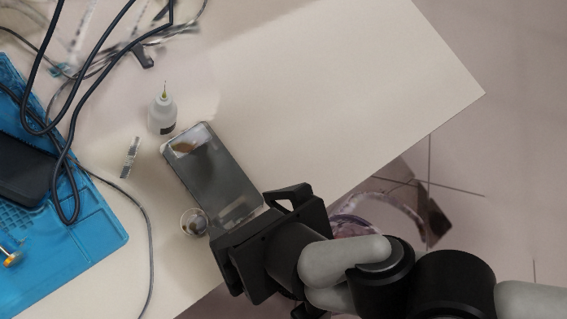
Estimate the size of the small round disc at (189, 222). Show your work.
Real size ≈ 3.4 cm
Endpoints: (180, 222), (208, 222)
Apparent size = 208 − 180 = 28 px
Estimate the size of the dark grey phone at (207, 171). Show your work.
Real size ≈ 14.2 cm
Endpoints: (180, 133), (243, 219)
Apparent size = √((243 − 180)² + (219 − 133)²) = 107 px
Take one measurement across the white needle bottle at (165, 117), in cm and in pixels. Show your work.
Real size ≈ 3.4 cm
Endpoints: (148, 116), (176, 119)
Apparent size = √((176 − 148)² + (119 − 116)²) = 28 px
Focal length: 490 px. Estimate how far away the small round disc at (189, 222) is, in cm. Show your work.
Depth = focal length × real size ÷ apparent size = 490 × 3.4 ÷ 28 = 59.5 cm
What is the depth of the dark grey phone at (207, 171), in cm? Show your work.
Depth = focal length × real size ÷ apparent size = 490 × 14.2 ÷ 107 = 65.0 cm
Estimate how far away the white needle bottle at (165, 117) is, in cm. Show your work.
Depth = focal length × real size ÷ apparent size = 490 × 3.4 ÷ 28 = 59.5 cm
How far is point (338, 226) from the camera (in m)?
1.284
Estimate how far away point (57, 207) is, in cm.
56.1
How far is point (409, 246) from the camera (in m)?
0.390
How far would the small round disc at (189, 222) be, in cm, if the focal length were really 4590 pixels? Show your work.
Depth = focal length × real size ÷ apparent size = 4590 × 3.4 ÷ 28 = 557.4 cm
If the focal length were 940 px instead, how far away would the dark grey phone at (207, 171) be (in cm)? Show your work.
Depth = focal length × real size ÷ apparent size = 940 × 14.2 ÷ 107 = 124.7 cm
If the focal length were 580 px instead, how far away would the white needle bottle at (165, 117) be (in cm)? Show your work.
Depth = focal length × real size ÷ apparent size = 580 × 3.4 ÷ 28 = 70.4 cm
